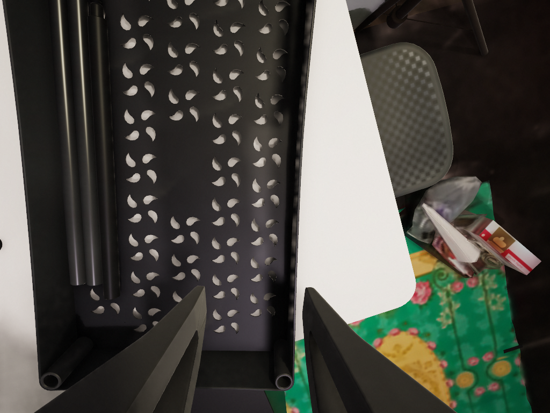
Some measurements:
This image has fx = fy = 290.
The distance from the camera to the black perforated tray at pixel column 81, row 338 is 25.9 centimetres.
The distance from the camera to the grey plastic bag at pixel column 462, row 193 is 80.2 centimetres.
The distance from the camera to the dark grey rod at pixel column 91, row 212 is 23.0 centimetres.
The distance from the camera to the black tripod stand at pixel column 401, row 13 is 73.3 centimetres.
